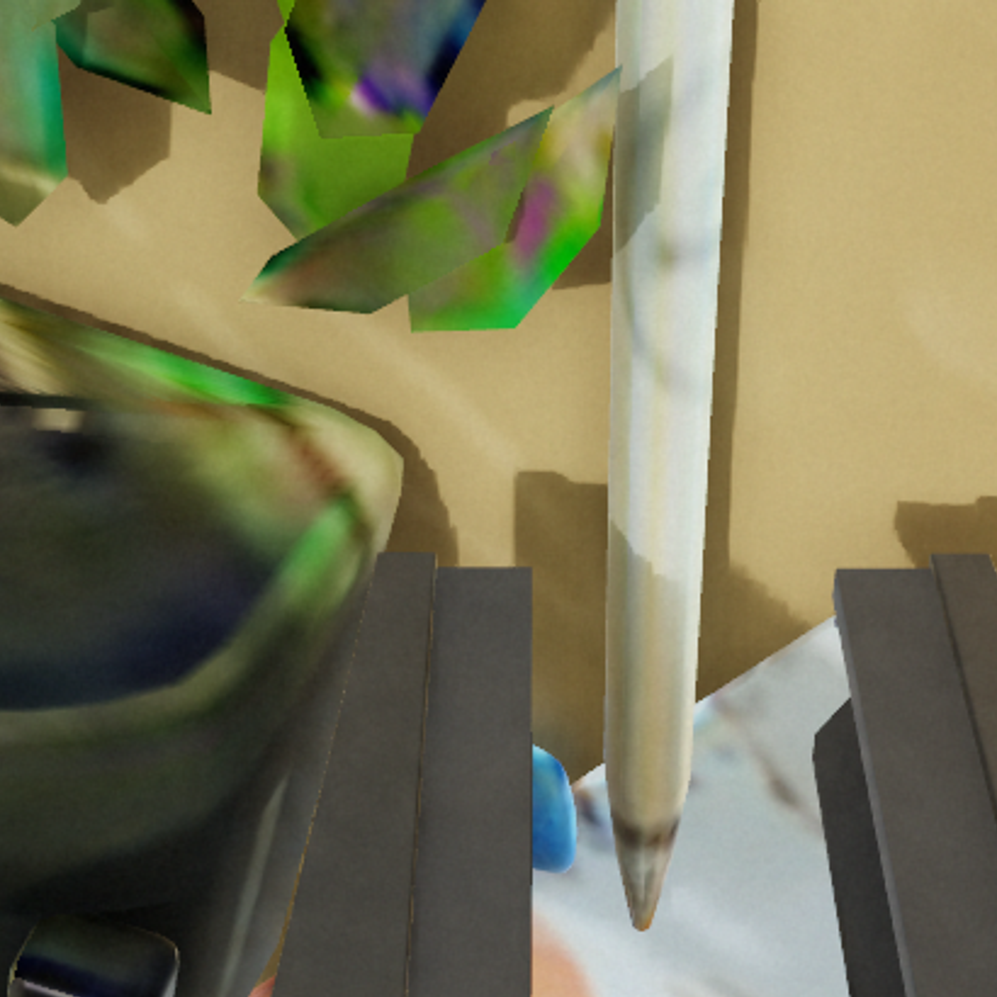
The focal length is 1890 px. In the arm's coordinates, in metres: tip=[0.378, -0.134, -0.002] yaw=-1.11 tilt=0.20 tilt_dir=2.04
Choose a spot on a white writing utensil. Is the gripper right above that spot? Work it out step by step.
White writing utensil: at (660, 105)
Where the gripper would land: (715, 512)
Gap right in the picture ≈ -0.005 m
Gap up in the picture ≈ 0.044 m
Picture right, in the arm's axes = (cos(yaw), sin(yaw)) = (cos(-1.11), sin(-1.11)) = (0.445, -0.896)
Picture up, in the arm's axes = (-sin(yaw), cos(yaw)) = (0.896, 0.445)
Move = gap right × picture right + gap up × picture up = -0.005 × (0.445, -0.896) + 0.044 × (0.896, 0.445) = (0.037, 0.024) m
Target = tip + move = (0.378, -0.134) + (0.037, 0.024) = (0.415, -0.110) m
Length of the move = √(0.037² + 0.024²) = 0.044 m
Lined up (within 0.02 m)? 0.044 ≥ 0.02, so no
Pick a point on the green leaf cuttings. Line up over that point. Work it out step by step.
Green leaf cuttings: at (329, 54)
Where the gripper would land: (715, 512)
Gap right in the picture ≈ -0.026 m
Gap up in the picture ≈ 0.051 m
Picture right, in the arm's axes = (cos(yaw), sin(yaw)) = (cos(-1.11), sin(-1.11)) = (0.445, -0.896)
Picture up, in the arm's axes = (-sin(yaw), cos(yaw)) = (0.896, 0.445)
Move = gap right × picture right + gap up × picture up = -0.026 × (0.445, -0.896) + 0.051 × (0.896, 0.445) = (0.034, 0.046) m
Target = tip + move = (0.378, -0.134) + (0.034, 0.046) = (0.412, -0.088) m
Length of the move = √(0.034² + 0.046²) = 0.057 m
Lined up before the move (within 0.02 m)? 0.057 ≥ 0.02, so no
